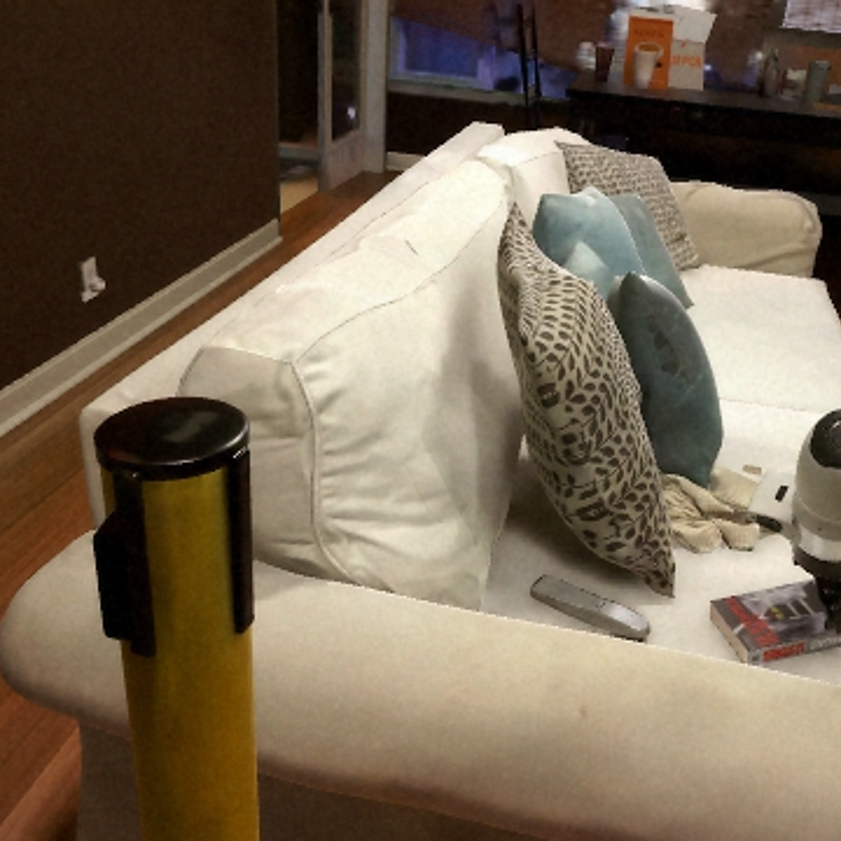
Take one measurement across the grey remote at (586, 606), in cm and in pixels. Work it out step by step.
Actual size ≈ 16.7 cm
Edge pixels: (533, 585), (650, 633)
Apparent size = √((650 − 533)² + (633 − 585)²) = 126 px
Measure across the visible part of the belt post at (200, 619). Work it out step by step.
Actual size ≈ 7.0 cm
Edge pixels: (102, 621), (254, 618)
Apparent size = √((254 − 102)² + (621 − 618)²) = 152 px
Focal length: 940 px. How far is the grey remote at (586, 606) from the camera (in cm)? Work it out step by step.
Distance from the camera = focal length × actual size ÷ apparent size = 940 × 16.7 ÷ 126 = 124.6 cm
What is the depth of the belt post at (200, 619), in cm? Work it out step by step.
Distance from the camera = focal length × actual size ÷ apparent size = 940 × 7.0 ÷ 152 = 43.3 cm
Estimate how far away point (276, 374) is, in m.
0.885
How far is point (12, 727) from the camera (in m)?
1.583
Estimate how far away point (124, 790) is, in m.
1.086
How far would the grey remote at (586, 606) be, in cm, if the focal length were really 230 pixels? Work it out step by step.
Distance from the camera = focal length × actual size ÷ apparent size = 230 × 16.7 ÷ 126 = 30.5 cm
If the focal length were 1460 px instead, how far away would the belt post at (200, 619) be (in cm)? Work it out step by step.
Distance from the camera = focal length × actual size ÷ apparent size = 1460 × 7.0 ÷ 152 = 67.2 cm
